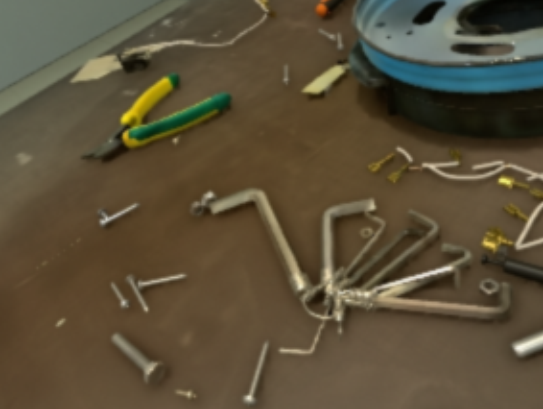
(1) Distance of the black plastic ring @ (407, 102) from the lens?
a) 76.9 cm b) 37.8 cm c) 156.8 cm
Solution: b)
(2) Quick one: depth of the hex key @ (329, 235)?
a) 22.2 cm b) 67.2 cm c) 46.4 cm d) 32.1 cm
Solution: d)
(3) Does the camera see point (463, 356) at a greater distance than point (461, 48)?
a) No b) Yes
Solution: a)
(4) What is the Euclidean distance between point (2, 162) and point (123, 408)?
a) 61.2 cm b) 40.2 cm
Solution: b)
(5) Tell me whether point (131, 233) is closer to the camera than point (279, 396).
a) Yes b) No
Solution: b)
